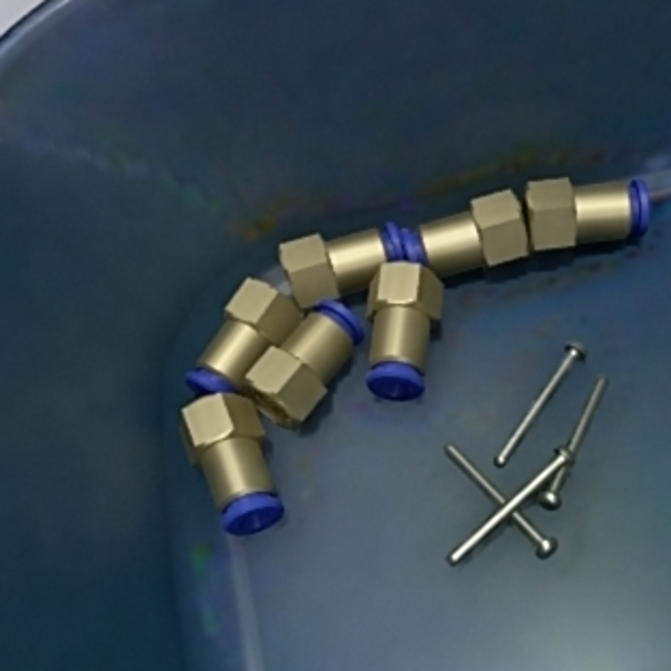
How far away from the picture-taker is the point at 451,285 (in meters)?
0.18

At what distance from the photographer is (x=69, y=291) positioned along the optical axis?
0.514 ft

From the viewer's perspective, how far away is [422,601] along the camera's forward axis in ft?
0.46

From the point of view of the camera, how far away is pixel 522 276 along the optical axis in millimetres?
181

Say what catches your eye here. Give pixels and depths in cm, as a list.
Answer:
- pipe connector (392, 364): 16.2 cm

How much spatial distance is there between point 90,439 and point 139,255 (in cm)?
4.4

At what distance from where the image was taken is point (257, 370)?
0.541 ft

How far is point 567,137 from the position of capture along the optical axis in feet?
0.59

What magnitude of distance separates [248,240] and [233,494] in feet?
0.21

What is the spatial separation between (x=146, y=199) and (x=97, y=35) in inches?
1.13

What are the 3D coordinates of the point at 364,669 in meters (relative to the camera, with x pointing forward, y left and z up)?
(0.137, -0.005, -0.063)

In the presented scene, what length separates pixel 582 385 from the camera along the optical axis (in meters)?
0.16

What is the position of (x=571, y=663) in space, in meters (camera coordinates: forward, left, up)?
(0.127, -0.043, -0.060)

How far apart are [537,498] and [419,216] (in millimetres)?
77

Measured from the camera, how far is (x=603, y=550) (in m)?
0.14
